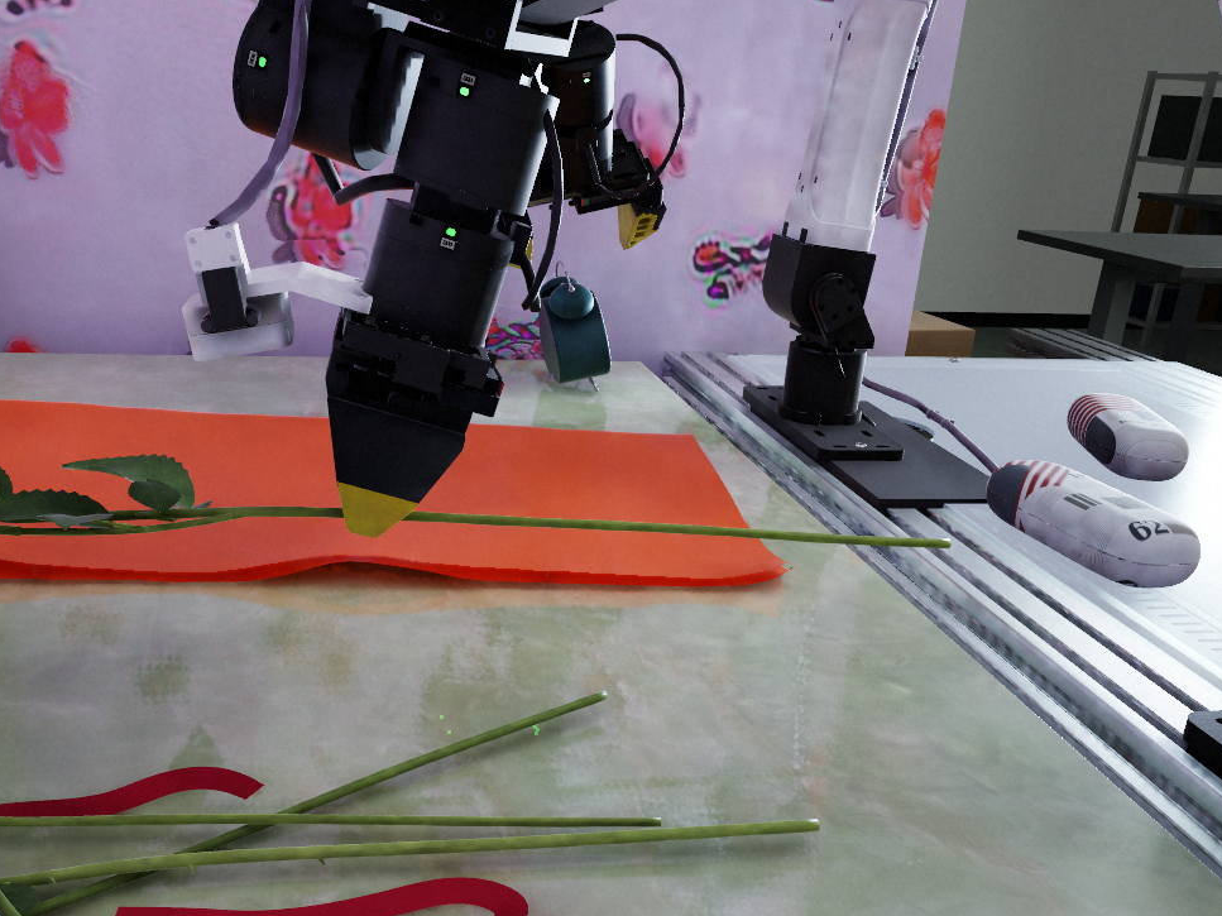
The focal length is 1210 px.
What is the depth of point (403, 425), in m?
0.51
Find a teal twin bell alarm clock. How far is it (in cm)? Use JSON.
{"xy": [570, 316], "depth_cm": 107.6}
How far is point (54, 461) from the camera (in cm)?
79.9
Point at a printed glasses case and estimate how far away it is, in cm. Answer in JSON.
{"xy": [1022, 499], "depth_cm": 78.8}
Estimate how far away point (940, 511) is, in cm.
85.0
